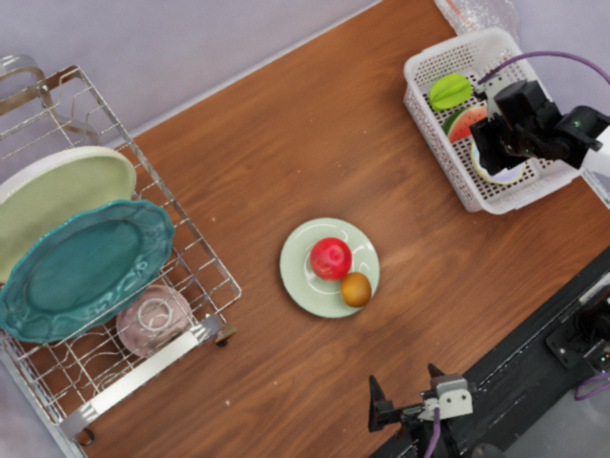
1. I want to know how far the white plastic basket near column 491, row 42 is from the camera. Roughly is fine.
135 centimeters
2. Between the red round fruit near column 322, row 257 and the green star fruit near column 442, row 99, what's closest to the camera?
the red round fruit
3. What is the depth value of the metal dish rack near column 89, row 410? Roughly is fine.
66 centimeters
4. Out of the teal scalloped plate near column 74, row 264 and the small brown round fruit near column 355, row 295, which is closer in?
the teal scalloped plate
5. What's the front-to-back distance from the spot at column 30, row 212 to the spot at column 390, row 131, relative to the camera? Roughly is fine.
63 centimeters
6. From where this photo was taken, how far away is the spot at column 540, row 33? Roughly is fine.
137 centimeters
